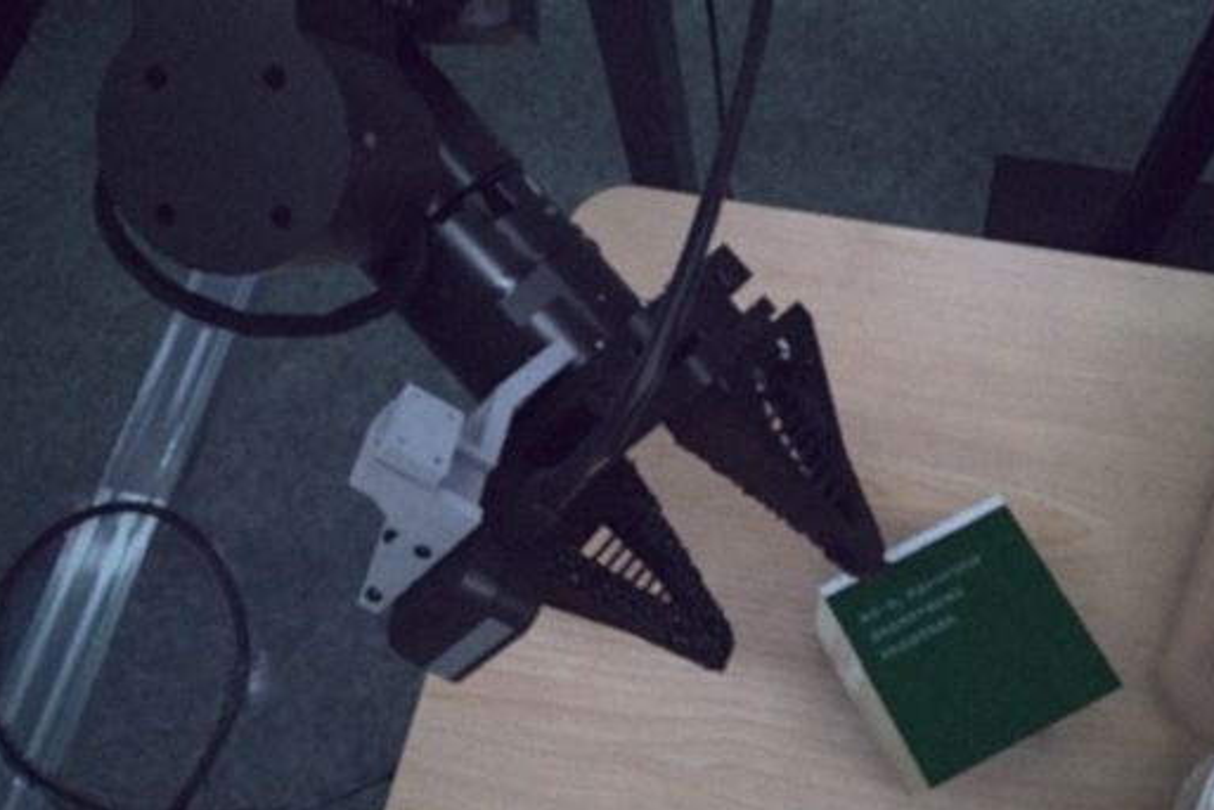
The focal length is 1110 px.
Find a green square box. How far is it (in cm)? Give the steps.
Pixel: (976, 647)
Edge pixels: (906, 541), (1015, 743)
Apparent span = sqrt((1015 - 906)^2 + (743 - 541)^2) = 230 px
Physical span: about 7.5 cm
Distance = focal length * physical span / apparent span = 1110 * 7.5 / 230 = 36.2 cm
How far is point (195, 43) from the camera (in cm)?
23.0
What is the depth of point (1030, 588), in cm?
38.1
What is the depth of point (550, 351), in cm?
29.3
